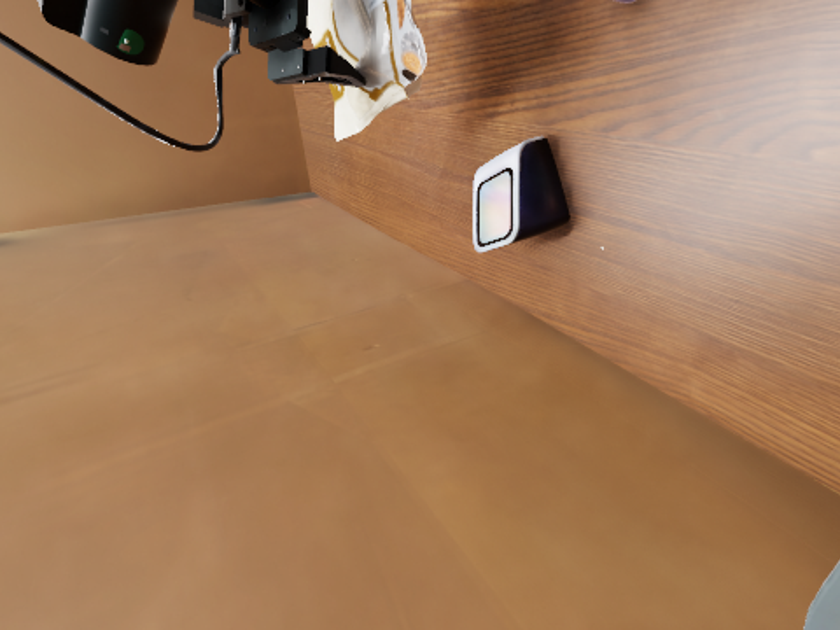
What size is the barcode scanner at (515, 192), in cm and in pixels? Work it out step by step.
Physical span ≈ 10.5 cm
Opposite edges: (474, 205), (559, 179)
Span in pixels = √((559 - 474)² + (205 - 179)²) = 89 px
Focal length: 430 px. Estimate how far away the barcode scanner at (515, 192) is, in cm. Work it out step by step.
Depth = focal length × physical span / span in pixels = 430 × 10.5 / 89 = 50.7 cm
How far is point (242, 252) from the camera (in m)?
0.81
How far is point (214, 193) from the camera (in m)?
1.08
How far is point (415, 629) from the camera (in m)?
0.27
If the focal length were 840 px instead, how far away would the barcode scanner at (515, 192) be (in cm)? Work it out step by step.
Depth = focal length × physical span / span in pixels = 840 × 10.5 / 89 = 99.1 cm
